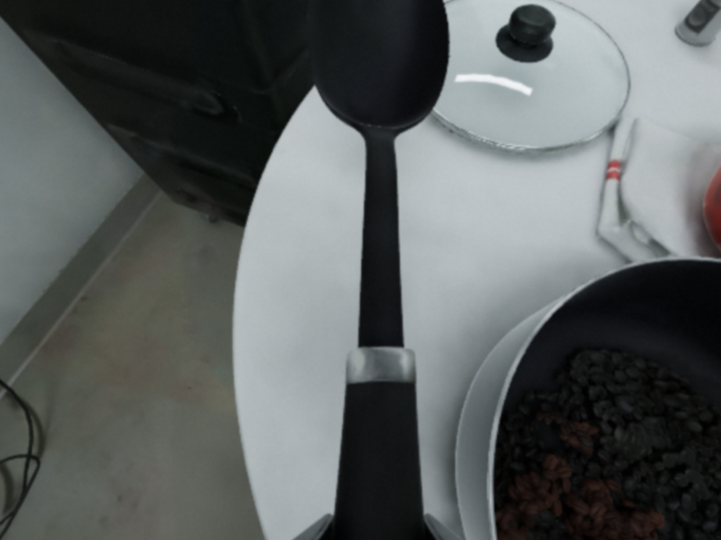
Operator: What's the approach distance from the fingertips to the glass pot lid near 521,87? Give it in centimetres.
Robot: 29.7
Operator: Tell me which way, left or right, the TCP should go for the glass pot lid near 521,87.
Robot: right
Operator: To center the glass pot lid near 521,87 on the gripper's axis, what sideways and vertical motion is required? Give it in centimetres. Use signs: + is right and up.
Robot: (14.3, 18.9)
